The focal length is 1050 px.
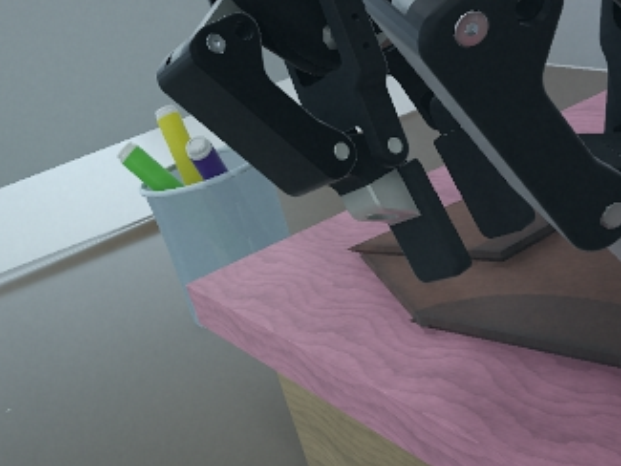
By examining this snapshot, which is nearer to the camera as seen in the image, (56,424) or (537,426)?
(537,426)

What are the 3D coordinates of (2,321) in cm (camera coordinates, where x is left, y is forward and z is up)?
(25.4, 85.9, -7.4)

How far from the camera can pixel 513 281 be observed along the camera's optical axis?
0.358 m

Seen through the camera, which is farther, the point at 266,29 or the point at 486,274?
the point at 486,274

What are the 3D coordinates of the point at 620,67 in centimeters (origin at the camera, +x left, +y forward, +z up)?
(-5.7, 19.8, 3.0)

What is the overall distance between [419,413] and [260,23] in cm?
12.5

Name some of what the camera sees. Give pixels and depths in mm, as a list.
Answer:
- purple pen [199, 153]: 645 mm
- green pen [136, 161]: 692 mm

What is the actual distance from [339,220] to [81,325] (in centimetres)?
35.9

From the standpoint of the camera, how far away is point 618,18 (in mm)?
196

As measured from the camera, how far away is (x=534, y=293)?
0.344 meters

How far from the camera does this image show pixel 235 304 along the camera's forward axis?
1.408ft

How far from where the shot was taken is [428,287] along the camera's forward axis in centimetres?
37.4

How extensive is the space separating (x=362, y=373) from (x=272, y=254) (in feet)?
0.480

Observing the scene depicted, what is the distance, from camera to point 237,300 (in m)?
0.433

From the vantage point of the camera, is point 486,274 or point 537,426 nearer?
point 537,426

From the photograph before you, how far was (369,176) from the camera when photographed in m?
0.313

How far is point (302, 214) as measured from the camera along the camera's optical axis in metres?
0.888

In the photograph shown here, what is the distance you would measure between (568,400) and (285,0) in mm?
137
